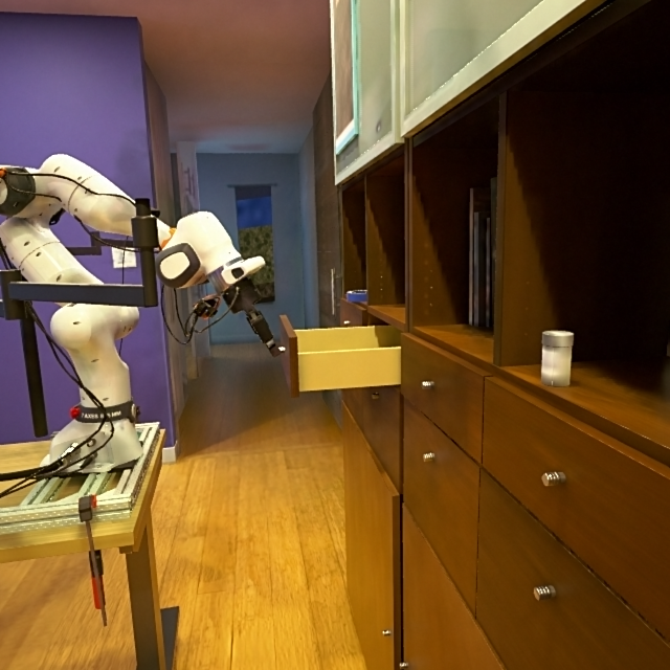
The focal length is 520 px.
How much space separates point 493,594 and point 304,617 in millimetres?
1322

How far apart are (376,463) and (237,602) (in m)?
0.995

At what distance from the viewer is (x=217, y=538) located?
2270 millimetres

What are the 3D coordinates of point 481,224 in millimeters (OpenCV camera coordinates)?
(264, -200, 938)

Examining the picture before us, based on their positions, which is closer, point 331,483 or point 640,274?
point 640,274

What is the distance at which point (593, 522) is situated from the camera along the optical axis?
455mm

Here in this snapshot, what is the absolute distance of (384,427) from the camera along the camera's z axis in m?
1.182

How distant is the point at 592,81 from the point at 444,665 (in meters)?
0.875

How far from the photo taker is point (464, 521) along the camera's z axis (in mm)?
741

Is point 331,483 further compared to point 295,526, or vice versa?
point 331,483

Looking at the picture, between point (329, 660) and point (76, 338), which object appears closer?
point (76, 338)

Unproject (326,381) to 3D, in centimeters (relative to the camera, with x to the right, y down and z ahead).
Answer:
(-1.8, 9.4, 104.4)

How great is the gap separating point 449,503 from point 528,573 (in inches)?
9.10

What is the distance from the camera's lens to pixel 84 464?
1156 mm

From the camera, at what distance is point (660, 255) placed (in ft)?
2.165

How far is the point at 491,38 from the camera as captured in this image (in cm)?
59.5

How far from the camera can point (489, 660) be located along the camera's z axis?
2.214ft
